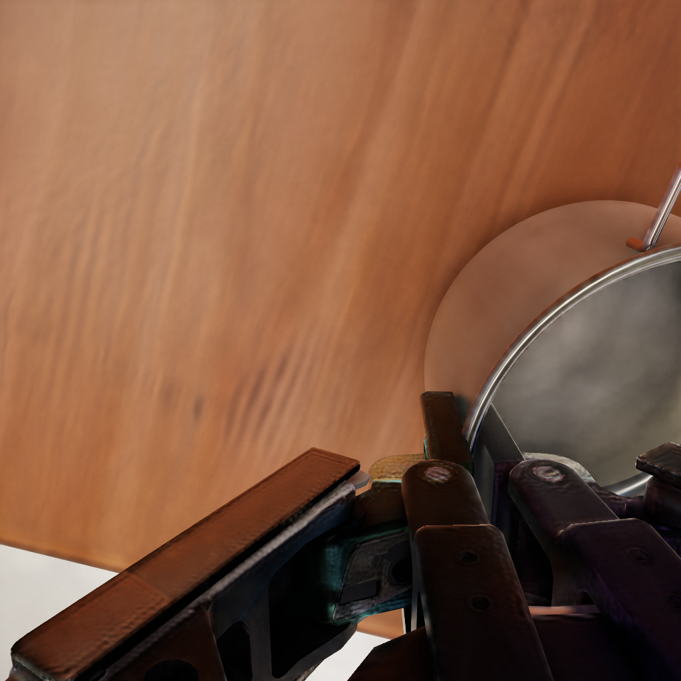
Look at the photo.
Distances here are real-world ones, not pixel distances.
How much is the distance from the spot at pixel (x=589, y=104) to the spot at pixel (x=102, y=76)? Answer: About 5.2 inches
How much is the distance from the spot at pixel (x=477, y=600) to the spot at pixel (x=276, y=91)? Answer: About 6.0 inches
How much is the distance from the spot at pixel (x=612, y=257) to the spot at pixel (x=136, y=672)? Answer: About 4.4 inches
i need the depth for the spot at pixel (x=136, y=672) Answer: About 3.2 inches
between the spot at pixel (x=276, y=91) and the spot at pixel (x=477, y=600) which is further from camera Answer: The spot at pixel (x=276, y=91)
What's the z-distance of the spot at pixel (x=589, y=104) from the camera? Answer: About 8.0 inches
